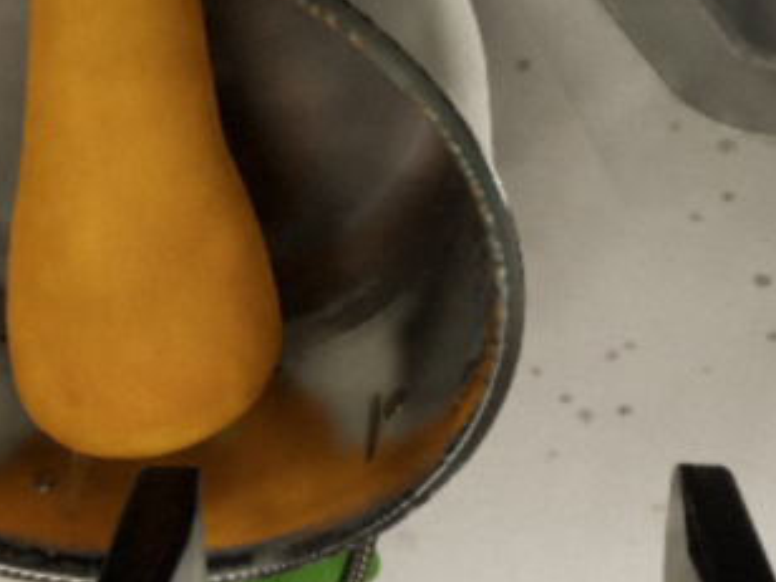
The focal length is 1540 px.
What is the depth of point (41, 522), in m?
0.257
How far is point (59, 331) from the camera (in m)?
0.240
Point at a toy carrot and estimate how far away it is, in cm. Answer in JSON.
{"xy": [139, 351], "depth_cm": 23.8}
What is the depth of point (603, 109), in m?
0.268
